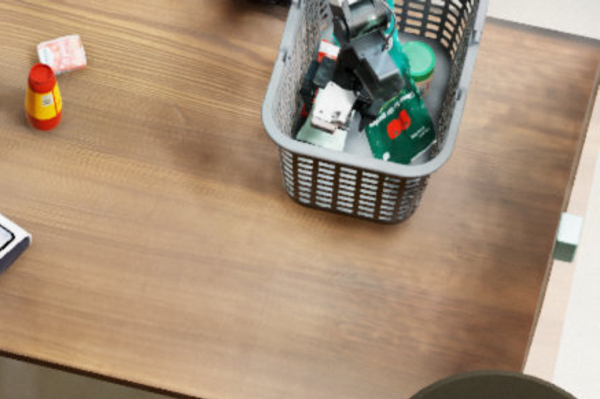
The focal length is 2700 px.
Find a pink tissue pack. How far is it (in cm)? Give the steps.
Location: (51, 54)
Opposite edges: (57, 38), (66, 72)
Apparent size = √((66 − 57)² + (72 − 38)²) = 35 px
True size ≈ 6.0 cm
Depth = focal length × true size / apparent size = 2700 × 6.0 / 35 = 462.9 cm
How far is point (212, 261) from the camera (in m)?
4.37
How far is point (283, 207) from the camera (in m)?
4.41
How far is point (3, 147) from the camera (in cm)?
446.6
